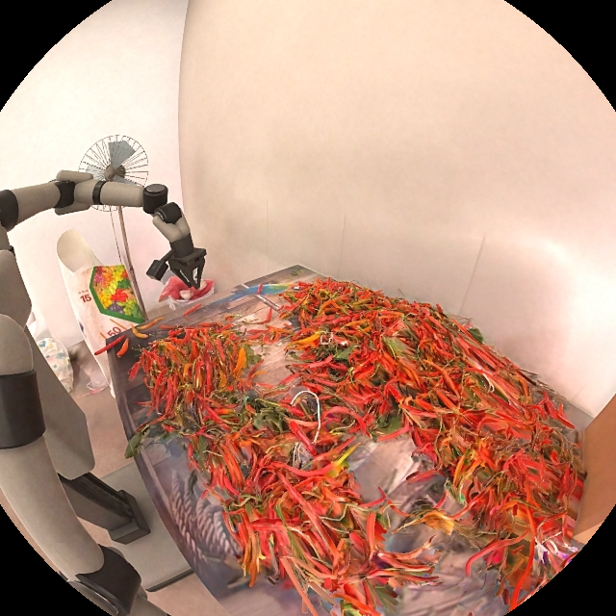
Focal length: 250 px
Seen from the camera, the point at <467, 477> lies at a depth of 25.7 cm.
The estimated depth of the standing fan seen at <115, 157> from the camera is 86.9 cm.
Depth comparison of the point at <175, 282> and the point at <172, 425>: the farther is the point at <175, 282>.
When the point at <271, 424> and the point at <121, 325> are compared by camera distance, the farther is the point at <121, 325>.
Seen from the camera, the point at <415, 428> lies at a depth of 34.1 cm.
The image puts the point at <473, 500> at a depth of 22.4 cm.
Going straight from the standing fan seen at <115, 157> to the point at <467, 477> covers 171.8 cm.
